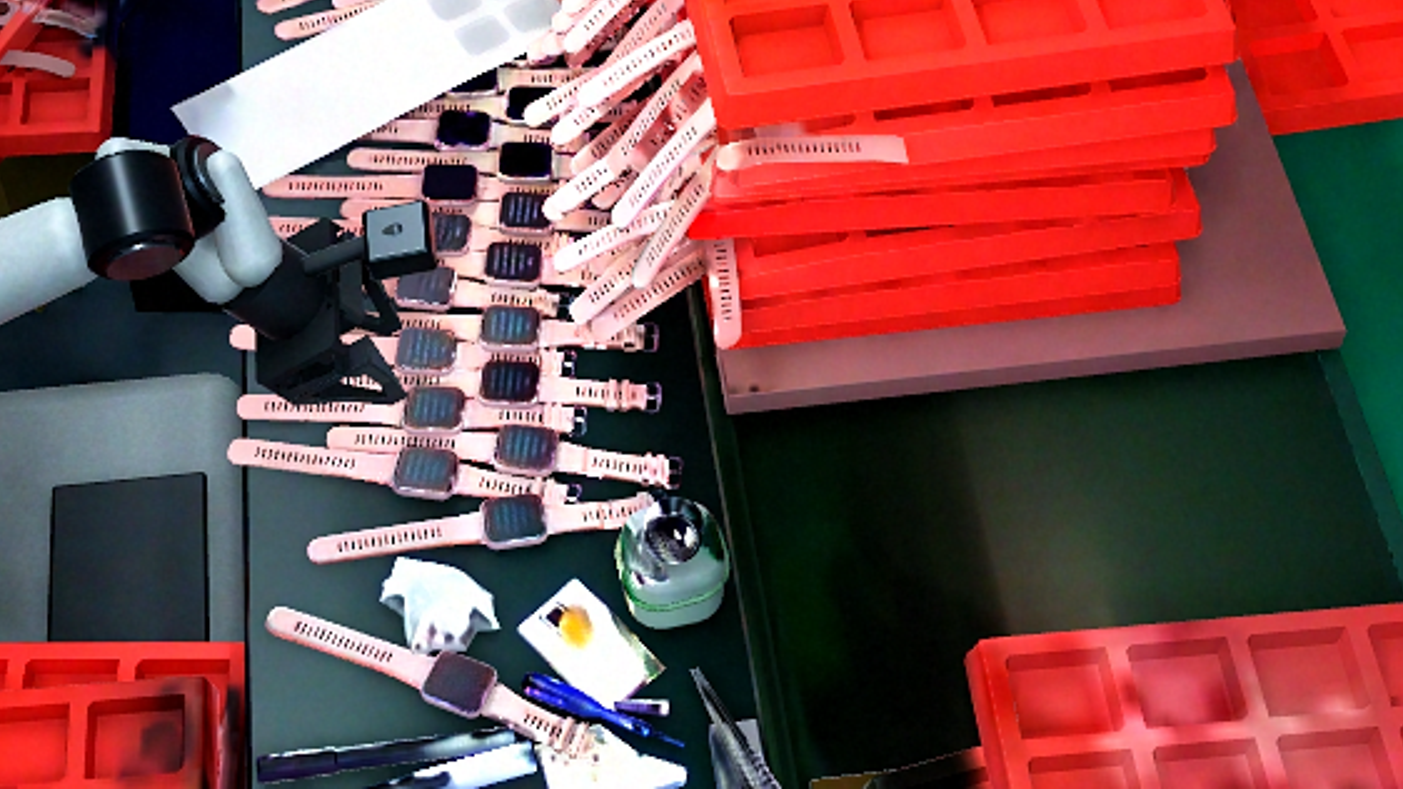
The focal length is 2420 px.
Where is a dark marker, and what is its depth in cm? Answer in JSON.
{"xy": [350, 760], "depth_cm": 154.6}
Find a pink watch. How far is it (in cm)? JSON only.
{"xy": [530, 388], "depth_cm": 172.8}
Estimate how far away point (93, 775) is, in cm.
162.5
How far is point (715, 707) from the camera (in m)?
1.587
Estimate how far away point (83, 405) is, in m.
2.417
